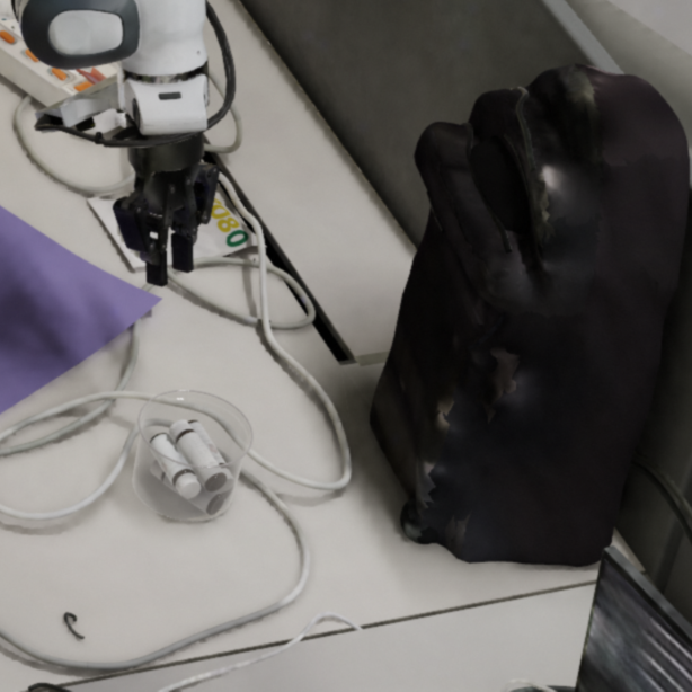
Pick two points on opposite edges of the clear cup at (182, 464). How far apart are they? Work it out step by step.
Real span ≈ 12.9 cm
Edge pixels: (166, 515), (207, 393)
Apparent span = sqrt((207 - 166)^2 + (515 - 393)^2) = 129 px
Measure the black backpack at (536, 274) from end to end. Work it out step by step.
Real span ≈ 49.7 cm
Edge pixels: (487, 562), (572, 64)
Apparent span = sqrt((572 - 487)^2 + (562 - 64)^2) = 505 px
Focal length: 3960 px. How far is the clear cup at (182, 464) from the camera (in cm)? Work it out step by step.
Depth = focal length * real span / apparent span = 3960 * 12.9 / 129 = 396.0 cm
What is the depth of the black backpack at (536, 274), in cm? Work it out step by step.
Depth = focal length * real span / apparent span = 3960 * 49.7 / 505 = 389.7 cm
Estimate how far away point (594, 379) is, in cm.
372.4
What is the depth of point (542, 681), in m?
3.729
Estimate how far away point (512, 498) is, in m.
3.814
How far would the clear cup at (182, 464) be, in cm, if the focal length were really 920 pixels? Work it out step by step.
Depth = focal length * real span / apparent span = 920 * 12.9 / 129 = 92.0 cm
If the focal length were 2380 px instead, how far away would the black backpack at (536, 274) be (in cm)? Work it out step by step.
Depth = focal length * real span / apparent span = 2380 * 49.7 / 505 = 234.2 cm
